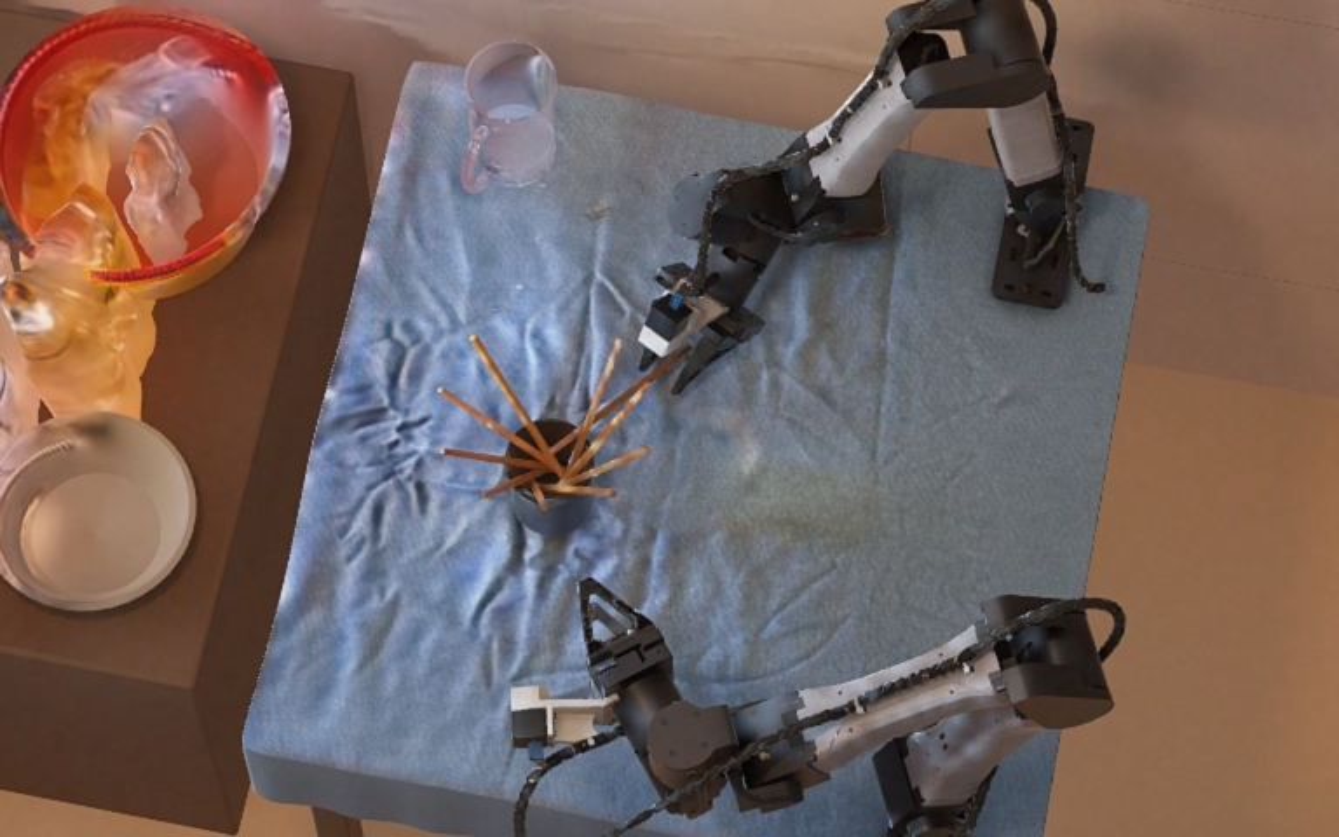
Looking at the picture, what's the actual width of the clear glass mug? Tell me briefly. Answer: Looks like 0.08 metres.
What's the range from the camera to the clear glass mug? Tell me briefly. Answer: Maybe 4.05 metres.
